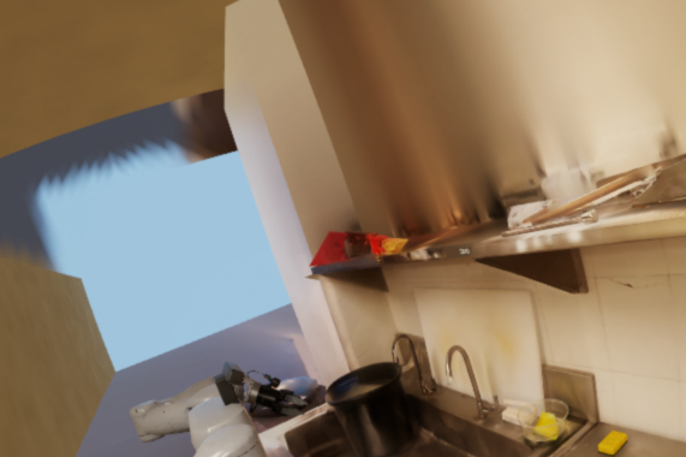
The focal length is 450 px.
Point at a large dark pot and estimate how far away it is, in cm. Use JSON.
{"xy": [387, 409], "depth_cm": 153.2}
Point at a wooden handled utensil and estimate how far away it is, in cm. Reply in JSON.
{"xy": [589, 199], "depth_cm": 62.1}
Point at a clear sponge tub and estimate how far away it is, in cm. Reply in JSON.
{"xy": [540, 433], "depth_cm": 101.1}
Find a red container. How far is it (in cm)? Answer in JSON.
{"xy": [333, 242], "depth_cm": 154.8}
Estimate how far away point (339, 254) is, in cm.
154.3
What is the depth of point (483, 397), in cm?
139.8
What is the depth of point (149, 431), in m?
1.209
